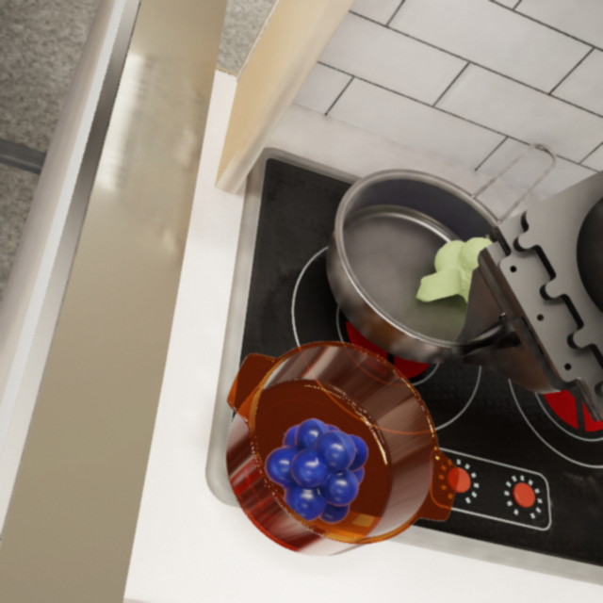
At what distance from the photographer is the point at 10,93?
1235 millimetres

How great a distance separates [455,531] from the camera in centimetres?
39.6

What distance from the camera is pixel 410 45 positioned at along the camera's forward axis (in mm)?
444

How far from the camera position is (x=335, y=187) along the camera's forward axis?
463 mm

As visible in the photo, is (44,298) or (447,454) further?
(447,454)

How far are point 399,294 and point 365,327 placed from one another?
1.48 inches

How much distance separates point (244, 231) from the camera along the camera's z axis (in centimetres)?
42.6

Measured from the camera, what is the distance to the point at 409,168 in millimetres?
500

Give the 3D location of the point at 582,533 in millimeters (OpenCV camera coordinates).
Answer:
(138, 114, 425)

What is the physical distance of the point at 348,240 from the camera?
0.420 metres

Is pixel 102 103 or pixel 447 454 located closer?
pixel 102 103

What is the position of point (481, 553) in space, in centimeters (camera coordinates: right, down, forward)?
(8.3, 11.6, 39.7)

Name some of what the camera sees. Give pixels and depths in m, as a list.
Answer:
- blue toy grapes [324,480]: 0.355 m

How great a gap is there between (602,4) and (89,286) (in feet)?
0.996

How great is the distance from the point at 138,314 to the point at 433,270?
0.749ft

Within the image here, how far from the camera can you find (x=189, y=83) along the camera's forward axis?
0.283 m

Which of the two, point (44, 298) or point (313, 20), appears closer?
point (44, 298)

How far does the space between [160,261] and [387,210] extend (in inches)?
8.43
